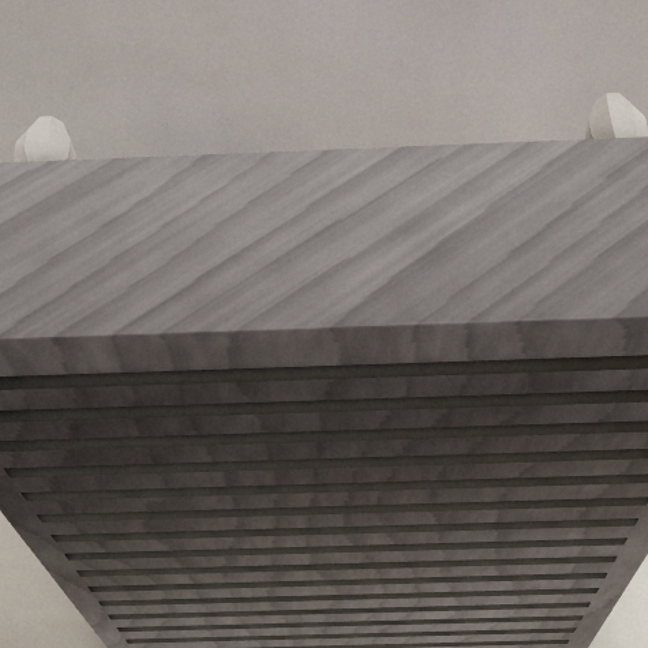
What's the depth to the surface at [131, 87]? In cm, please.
about 23.0 cm
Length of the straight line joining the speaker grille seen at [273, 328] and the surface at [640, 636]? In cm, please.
about 15.5 cm
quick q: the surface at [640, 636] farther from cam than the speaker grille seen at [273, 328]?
yes
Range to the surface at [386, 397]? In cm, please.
about 9.7 cm
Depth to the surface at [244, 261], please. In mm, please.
about 91 mm
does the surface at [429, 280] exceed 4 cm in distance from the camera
yes
